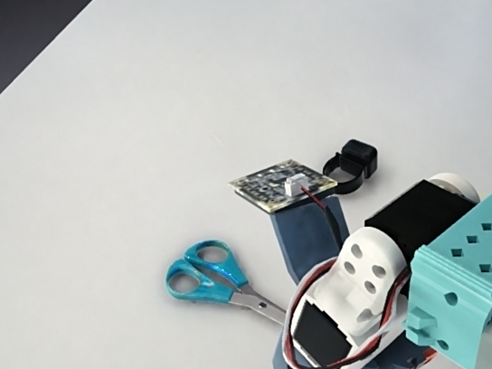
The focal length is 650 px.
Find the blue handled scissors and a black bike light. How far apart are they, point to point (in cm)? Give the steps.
Blue handled scissors: pixel (200, 294), depth ≈ 46.1 cm
Black bike light: pixel (355, 154), depth ≈ 53.9 cm
Offset in the image plane ≈ 16.2 cm
Depth offset = 53.9 - 46.1 = 7.8 cm
Straight-line distance = √(offset in the image plane² + depth offset²) = √(16.2² + 7.8²) = 18.0 cm
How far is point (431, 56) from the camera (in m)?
0.70
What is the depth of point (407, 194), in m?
0.23
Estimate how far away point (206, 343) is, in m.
0.44
